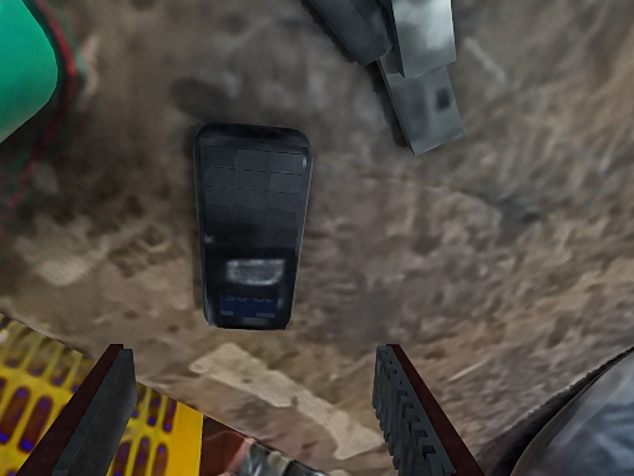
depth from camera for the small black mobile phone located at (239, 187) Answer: 16.2 cm.
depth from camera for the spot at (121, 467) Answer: 29.2 cm.
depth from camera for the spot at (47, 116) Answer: 14.2 cm.
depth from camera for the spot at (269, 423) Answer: 31.2 cm.
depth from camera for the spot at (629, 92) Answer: 17.6 cm.
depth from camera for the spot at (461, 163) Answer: 18.6 cm.
